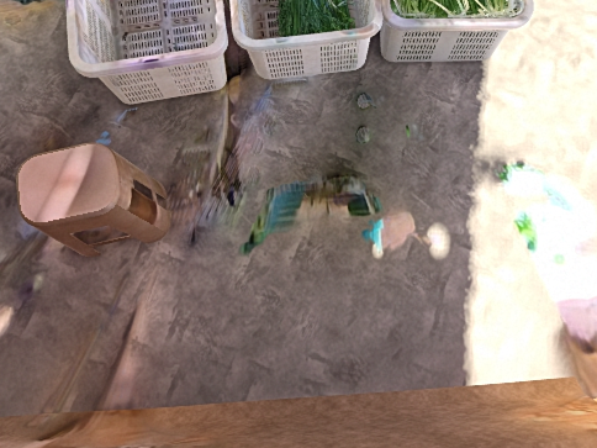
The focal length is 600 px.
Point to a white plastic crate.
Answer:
(88, 4)

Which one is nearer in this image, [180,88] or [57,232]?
[57,232]

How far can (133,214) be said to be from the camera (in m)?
1.764

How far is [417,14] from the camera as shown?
5.968ft

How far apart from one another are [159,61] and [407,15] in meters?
0.782

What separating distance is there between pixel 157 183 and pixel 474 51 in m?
1.191

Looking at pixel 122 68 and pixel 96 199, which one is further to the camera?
pixel 122 68

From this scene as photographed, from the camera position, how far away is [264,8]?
7.286 ft

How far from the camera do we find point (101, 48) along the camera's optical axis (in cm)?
205.5

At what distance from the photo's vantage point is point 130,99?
216.6 cm

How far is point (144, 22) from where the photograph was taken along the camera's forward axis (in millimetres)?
2226

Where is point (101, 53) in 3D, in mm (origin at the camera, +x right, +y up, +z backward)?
(-674, 589, -2047)

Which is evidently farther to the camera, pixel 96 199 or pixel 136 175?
pixel 136 175

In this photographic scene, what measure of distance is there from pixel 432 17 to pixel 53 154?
47.57 inches

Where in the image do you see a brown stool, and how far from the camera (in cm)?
(58,191), 164.8 cm

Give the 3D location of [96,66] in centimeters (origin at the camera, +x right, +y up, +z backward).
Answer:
(-60.8, 48.1, -180.5)

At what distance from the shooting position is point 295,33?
7.064 feet

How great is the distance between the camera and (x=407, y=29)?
71.34 inches

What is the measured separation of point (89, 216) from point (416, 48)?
3.935 feet
